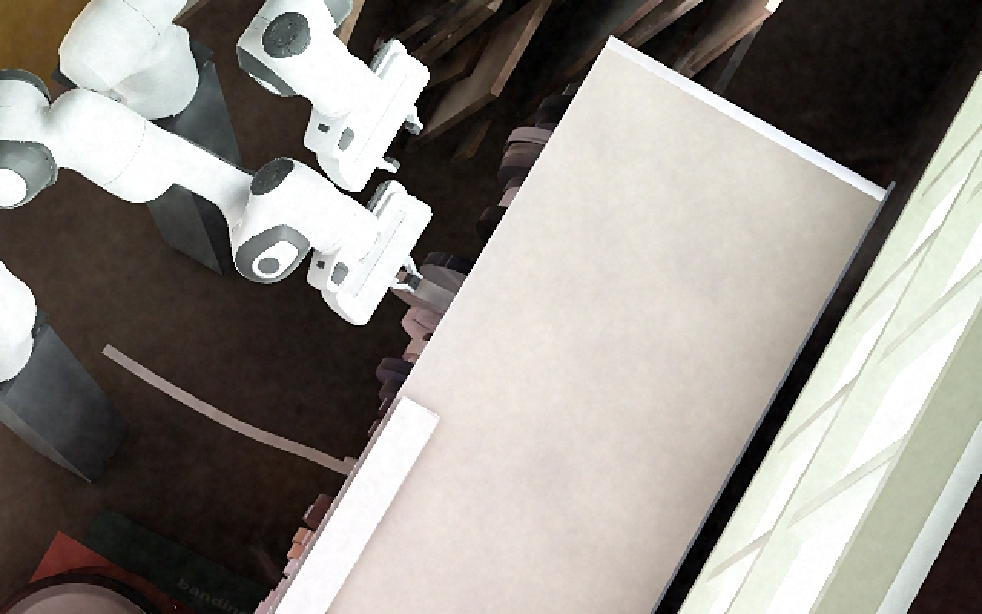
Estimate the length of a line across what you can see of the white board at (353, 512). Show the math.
Actual size ≈ 5.8 cm
Endpoints: (339, 504), (376, 526)
Apparent size = √((376 − 339)² + (526 − 504)²) = 43 px
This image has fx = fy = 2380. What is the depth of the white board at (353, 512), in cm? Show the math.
Distance from the camera = focal length × actual size / apparent size = 2380 × 5.8 / 43 = 321.0 cm
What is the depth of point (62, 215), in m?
4.911
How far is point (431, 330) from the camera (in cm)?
351.4
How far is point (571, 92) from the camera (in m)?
3.574
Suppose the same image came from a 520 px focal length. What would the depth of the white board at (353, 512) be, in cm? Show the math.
Distance from the camera = focal length × actual size / apparent size = 520 × 5.8 / 43 = 70.1 cm
